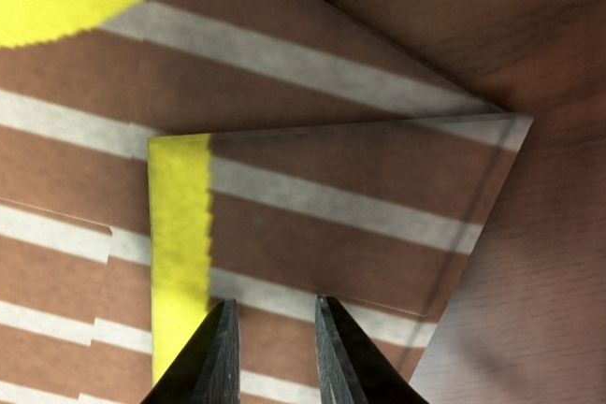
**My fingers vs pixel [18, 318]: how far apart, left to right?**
Close to 6.8 cm left.

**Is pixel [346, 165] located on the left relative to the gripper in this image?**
nope

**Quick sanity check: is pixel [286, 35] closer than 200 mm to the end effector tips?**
yep

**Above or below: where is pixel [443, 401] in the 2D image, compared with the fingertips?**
In the 2D image, pixel [443, 401] is below the fingertips.

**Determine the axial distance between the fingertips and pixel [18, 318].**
Approx. 1.1 cm.

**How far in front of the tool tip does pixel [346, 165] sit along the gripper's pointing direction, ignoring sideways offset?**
Looks like 1.4 cm.

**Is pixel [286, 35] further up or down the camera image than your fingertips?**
In the camera image, pixel [286, 35] appears further up.

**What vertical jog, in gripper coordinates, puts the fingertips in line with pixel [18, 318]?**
Move the gripper 1.0 cm down.

